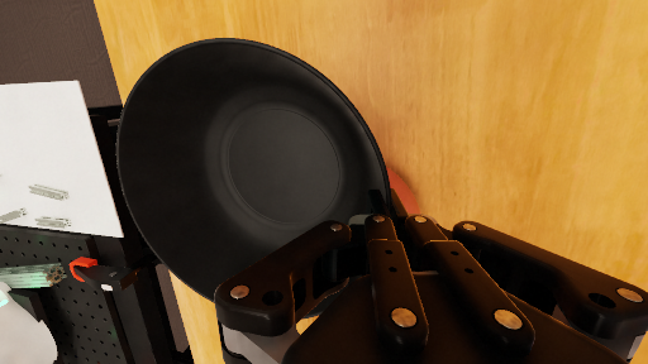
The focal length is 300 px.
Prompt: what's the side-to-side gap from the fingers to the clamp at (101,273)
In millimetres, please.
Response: 325 mm to the left

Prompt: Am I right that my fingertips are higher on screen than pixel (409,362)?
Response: yes

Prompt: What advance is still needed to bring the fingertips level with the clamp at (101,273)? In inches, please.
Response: 6.4 in

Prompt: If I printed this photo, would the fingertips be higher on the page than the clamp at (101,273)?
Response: yes

